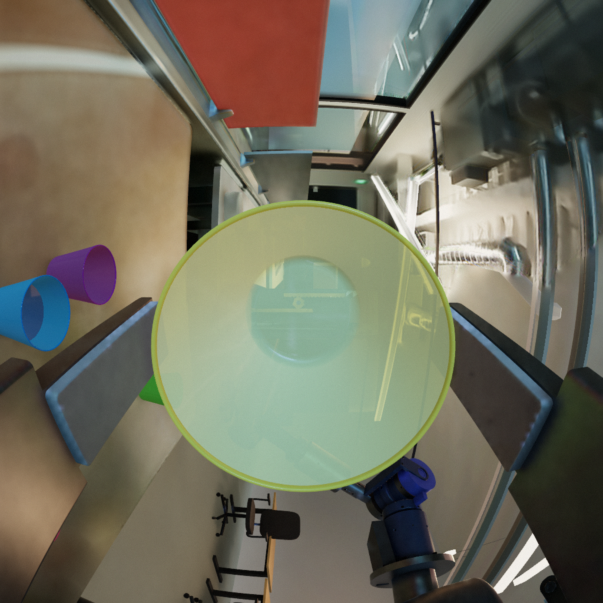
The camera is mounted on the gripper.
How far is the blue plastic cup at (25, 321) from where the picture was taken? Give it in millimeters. roughly 248mm
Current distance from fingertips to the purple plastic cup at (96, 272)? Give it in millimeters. roughly 422mm
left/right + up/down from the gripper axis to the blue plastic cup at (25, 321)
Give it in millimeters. 303mm left and 66mm down
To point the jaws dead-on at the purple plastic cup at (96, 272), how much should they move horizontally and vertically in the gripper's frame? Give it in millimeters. 295mm left and 50mm down
